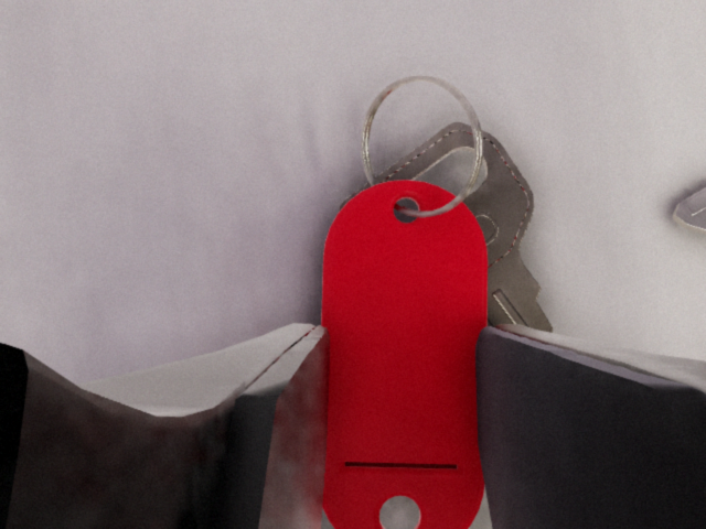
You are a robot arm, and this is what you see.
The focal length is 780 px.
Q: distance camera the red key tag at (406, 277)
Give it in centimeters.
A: 10.2 cm.
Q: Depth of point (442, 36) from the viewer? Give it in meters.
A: 0.124 m.
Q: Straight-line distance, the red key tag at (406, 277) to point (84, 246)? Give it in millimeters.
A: 52 mm.
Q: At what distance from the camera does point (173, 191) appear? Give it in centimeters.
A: 12.1 cm.
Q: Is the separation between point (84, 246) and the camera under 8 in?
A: Yes.
